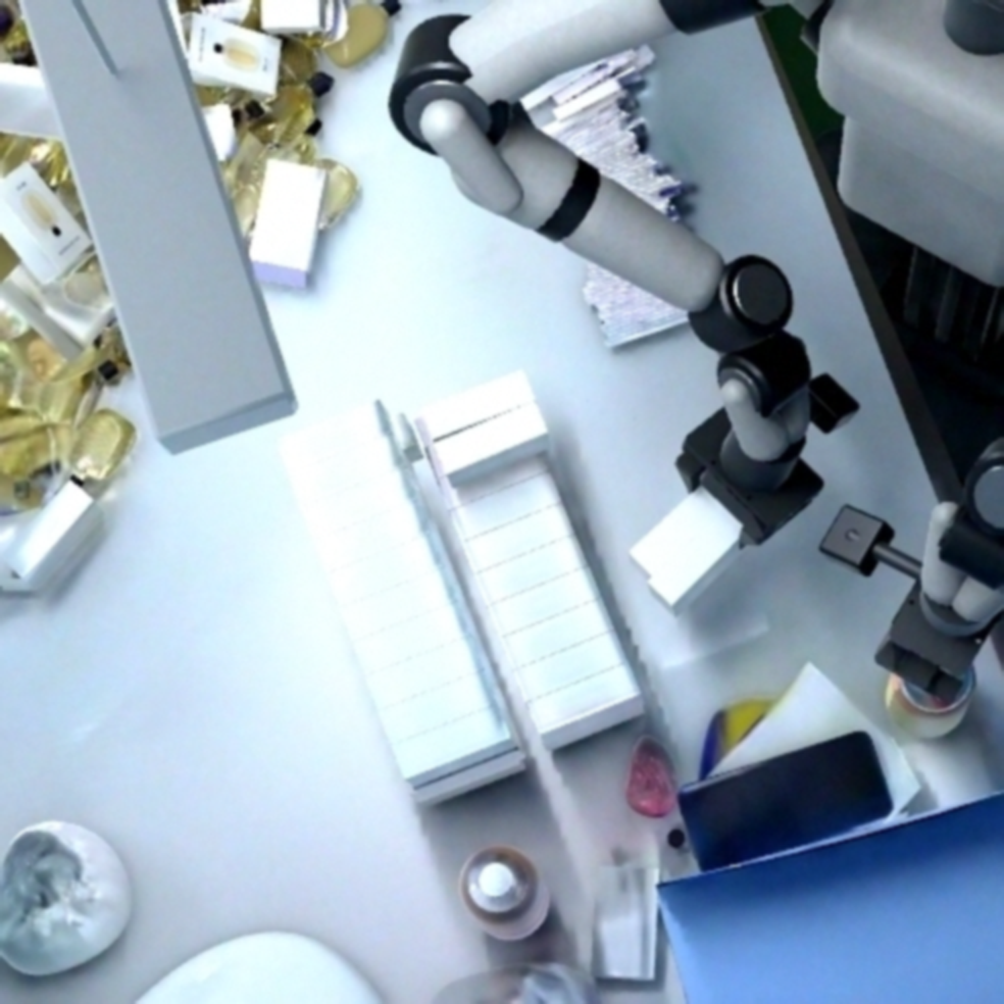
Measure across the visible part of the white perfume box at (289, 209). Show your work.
Actual size: about 10.6 cm
Edge pixels: (275, 284), (299, 164)
Size in pixels = sqrt((299 - 275)^2 + (284 - 164)^2) = 122 px
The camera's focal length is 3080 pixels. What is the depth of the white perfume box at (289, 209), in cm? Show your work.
Distance = focal length * actual size / size in pixels = 3080 * 10.6 / 122 = 267.6 cm
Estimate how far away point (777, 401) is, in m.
2.34
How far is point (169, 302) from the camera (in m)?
1.51
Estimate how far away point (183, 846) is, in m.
2.60
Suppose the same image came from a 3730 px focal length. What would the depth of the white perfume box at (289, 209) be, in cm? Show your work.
Distance = focal length * actual size / size in pixels = 3730 * 10.6 / 122 = 324.1 cm
